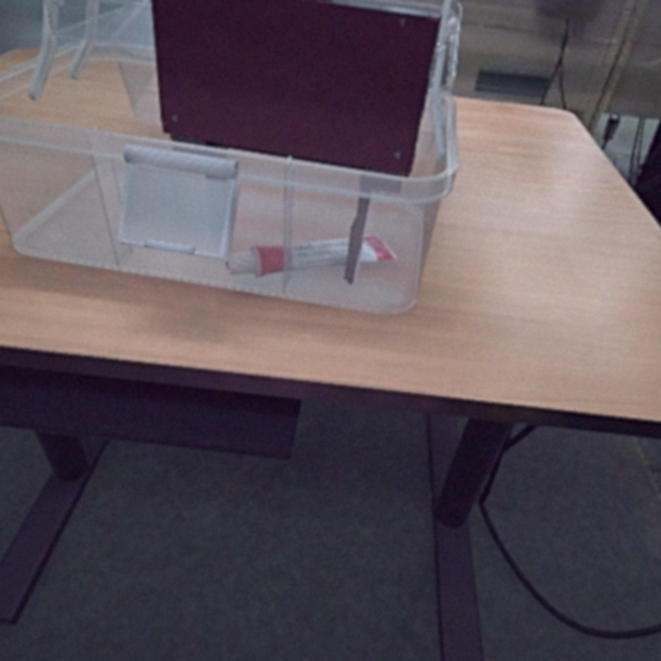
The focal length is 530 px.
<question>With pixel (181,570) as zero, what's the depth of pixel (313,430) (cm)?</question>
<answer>Just about 22.5 centimetres.</answer>
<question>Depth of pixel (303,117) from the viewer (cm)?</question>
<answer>32.2 centimetres, roughly.</answer>
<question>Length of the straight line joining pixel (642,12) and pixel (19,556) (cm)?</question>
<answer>Around 191.2 centimetres.</answer>
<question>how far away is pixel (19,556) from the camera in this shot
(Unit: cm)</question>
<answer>Its depth is about 80.2 centimetres.</answer>
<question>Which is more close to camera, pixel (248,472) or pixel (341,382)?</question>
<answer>Pixel (341,382) sits closer.</answer>
